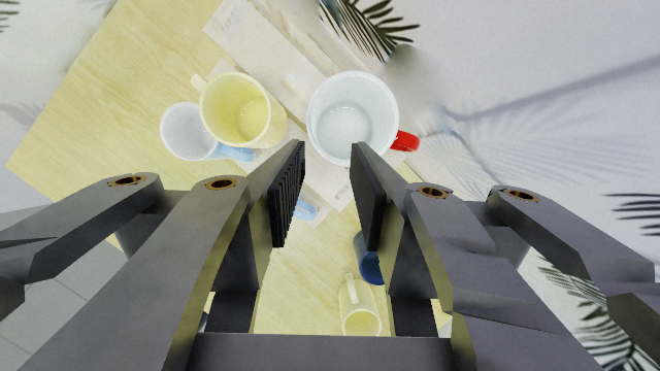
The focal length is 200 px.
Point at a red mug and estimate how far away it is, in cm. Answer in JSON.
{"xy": [364, 113], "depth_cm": 25.2}
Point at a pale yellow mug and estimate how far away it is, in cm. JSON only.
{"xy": [352, 291], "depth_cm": 40.3}
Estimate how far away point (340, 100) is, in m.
0.240
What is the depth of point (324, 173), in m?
0.330
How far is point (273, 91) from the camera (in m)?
0.254
